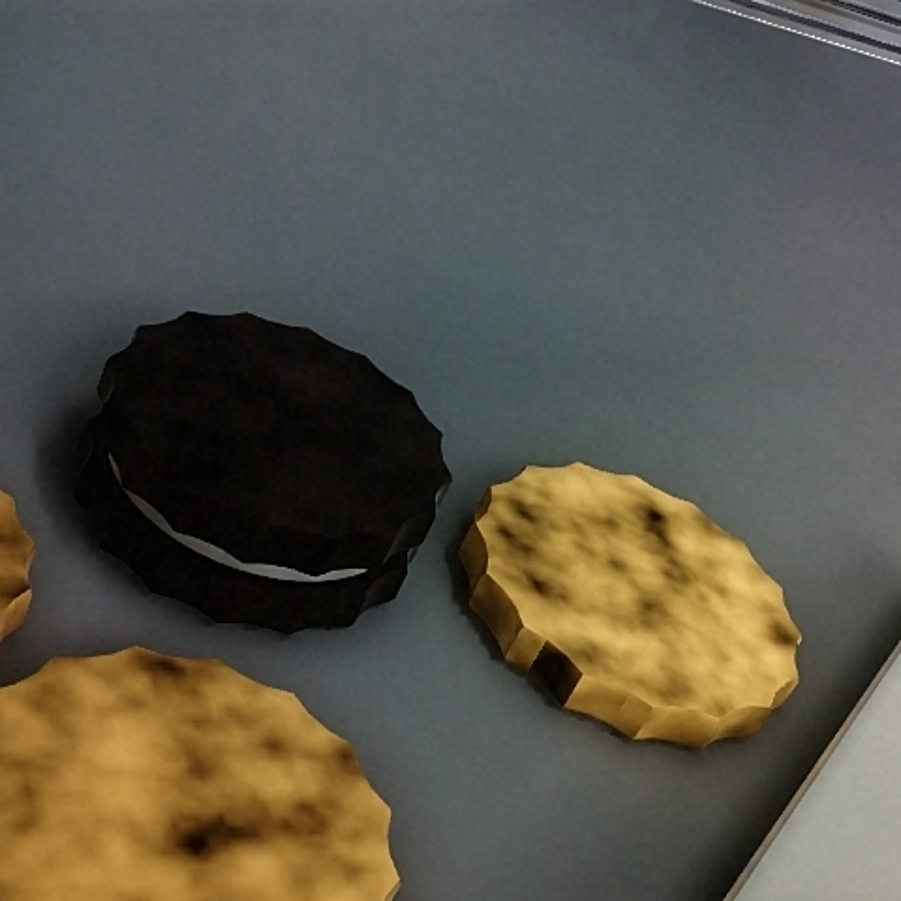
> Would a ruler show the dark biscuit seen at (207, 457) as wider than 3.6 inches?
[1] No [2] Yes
1
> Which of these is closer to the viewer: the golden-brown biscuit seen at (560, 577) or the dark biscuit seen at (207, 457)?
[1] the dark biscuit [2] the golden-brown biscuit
1
